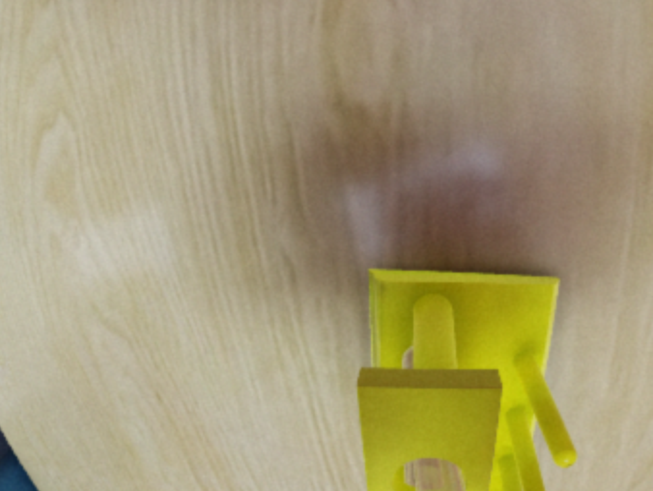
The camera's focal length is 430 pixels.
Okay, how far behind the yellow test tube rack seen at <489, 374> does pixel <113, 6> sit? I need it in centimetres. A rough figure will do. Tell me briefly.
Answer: by 8cm
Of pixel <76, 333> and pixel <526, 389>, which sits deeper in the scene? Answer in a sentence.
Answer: The farther one is pixel <76, 333>.
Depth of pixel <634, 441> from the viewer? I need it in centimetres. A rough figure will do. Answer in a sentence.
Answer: It's roughly 18cm from the lens.
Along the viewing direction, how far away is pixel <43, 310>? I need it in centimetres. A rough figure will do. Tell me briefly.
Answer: 24cm, roughly.
